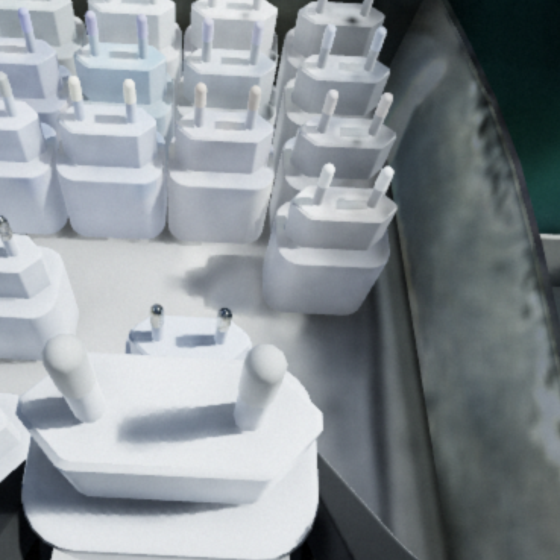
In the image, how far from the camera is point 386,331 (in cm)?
25.9

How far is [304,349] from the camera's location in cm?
25.0

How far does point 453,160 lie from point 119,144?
0.13 meters

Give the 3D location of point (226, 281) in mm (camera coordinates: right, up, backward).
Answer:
(-22, 0, -259)

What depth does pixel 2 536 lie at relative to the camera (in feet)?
0.25

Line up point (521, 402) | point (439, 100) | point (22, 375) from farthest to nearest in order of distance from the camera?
point (439, 100) > point (22, 375) > point (521, 402)

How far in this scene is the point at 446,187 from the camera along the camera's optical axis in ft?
0.83

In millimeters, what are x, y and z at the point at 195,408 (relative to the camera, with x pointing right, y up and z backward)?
(-10, -15, -72)

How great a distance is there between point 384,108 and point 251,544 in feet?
0.54

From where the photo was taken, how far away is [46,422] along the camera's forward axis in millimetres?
69

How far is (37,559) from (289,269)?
0.14 m

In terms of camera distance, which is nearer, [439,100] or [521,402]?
[521,402]

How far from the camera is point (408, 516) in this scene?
22.8 cm

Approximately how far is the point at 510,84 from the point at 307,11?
0.413ft

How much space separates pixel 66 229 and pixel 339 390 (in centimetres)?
13.0

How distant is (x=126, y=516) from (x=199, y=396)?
0.02m

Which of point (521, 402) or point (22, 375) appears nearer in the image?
point (521, 402)

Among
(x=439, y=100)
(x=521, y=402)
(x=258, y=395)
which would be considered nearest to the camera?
(x=258, y=395)

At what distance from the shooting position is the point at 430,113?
0.888 feet

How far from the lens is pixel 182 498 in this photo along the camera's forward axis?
0.08 metres

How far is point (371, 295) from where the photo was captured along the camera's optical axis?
0.872 feet

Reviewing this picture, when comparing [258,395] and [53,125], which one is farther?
[53,125]

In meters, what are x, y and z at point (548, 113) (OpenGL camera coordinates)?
(0.140, 0.088, -0.345)
